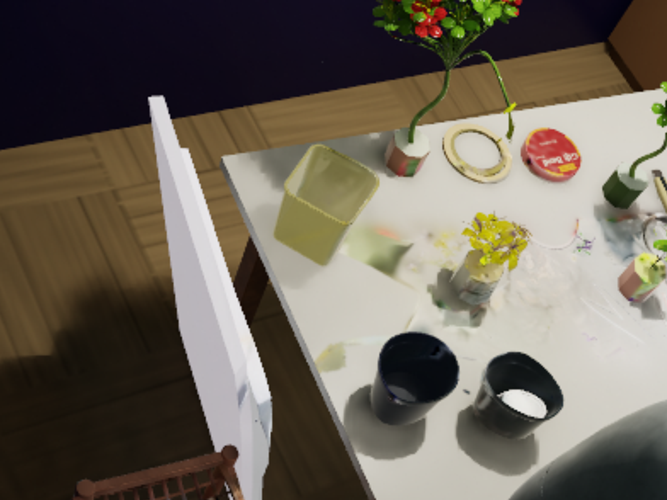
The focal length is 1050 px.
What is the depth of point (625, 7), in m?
2.260
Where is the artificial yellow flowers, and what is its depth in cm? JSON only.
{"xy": [473, 283], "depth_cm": 131.3}
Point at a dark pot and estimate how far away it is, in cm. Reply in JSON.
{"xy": [421, 363], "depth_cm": 123.4}
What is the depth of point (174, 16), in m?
1.617
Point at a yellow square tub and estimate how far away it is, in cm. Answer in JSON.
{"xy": [325, 177], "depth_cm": 129.2}
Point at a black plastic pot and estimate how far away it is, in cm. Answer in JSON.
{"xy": [495, 420], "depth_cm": 123.0}
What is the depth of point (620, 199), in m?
1.501
